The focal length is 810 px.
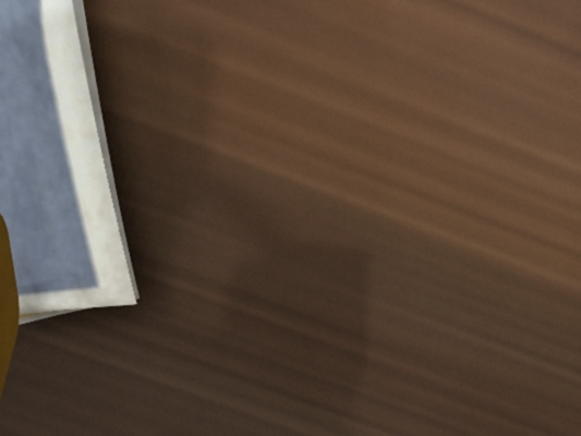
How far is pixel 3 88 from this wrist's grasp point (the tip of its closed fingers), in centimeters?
13.0

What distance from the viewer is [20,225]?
8.17 inches

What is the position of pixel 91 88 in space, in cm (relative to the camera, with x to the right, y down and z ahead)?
(-5.0, -3.2, 20.3)

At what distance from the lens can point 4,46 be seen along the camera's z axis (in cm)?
19.1

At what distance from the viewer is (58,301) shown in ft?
0.708

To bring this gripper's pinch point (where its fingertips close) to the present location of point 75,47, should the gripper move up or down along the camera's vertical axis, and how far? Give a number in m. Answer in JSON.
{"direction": "up", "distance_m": 0.044}

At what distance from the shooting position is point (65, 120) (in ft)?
0.651

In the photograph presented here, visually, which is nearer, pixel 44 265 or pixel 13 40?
pixel 13 40

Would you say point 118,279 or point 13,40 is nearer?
point 13,40

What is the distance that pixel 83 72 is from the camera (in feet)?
0.642

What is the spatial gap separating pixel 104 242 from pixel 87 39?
5.1 centimetres

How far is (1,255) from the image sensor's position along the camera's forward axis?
88 mm

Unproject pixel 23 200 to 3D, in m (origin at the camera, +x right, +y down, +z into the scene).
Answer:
(-0.067, -0.005, 0.205)

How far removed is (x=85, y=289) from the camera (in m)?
0.214

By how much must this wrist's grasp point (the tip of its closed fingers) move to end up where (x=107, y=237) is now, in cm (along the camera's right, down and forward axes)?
(-4.9, 0.1, 11.8)

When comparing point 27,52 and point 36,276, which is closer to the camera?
point 27,52

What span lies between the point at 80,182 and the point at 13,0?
46mm

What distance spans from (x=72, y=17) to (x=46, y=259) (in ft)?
0.205

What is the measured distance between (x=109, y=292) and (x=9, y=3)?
76 millimetres

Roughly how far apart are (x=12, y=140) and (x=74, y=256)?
33 millimetres

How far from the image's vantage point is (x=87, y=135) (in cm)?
20.0

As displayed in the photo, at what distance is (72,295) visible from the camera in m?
0.215

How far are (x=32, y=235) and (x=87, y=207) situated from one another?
1.7 centimetres

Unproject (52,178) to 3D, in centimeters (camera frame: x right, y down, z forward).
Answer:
(-5.9, -1.0, 20.3)
